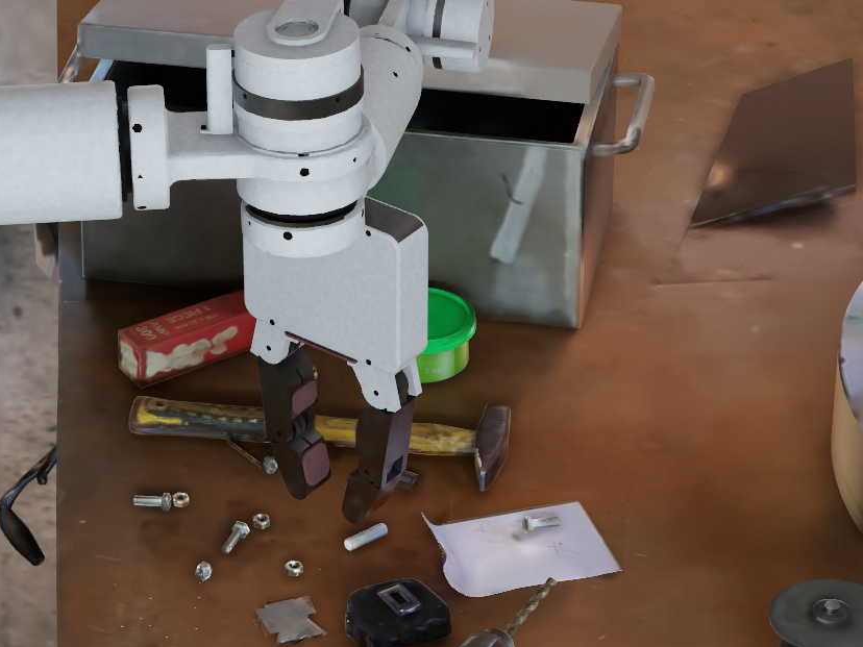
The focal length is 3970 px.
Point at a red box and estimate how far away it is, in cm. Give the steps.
Position in the image: (185, 336)
Endpoints: (176, 310), (196, 368)
Apparent size = sqrt((196 - 176)^2 + (368 - 310)^2) = 61 px
Physical size ≈ 5.4 cm
Depth = focal length * physical size / apparent size = 3970 * 5.4 / 61 = 351.4 cm
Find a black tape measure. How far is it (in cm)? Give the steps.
Position in the image: (373, 608)
Endpoints: (346, 633), (440, 599)
Apparent size = sqrt((440 - 346)^2 + (633 - 599)^2) = 100 px
Physical size ≈ 8.0 cm
Depth = focal length * physical size / apparent size = 3970 * 8.0 / 100 = 317.6 cm
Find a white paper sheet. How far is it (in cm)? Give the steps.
Position in the image: (572, 553)
Endpoints: (441, 555), (605, 542)
Apparent size = sqrt((605 - 441)^2 + (555 - 542)^2) = 165 px
Physical size ≈ 13.9 cm
Depth = focal length * physical size / apparent size = 3970 * 13.9 / 165 = 334.4 cm
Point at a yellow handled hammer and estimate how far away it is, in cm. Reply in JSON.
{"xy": [244, 420], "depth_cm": 336.5}
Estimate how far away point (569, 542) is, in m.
3.252
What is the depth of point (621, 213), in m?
3.698
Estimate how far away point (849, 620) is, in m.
3.022
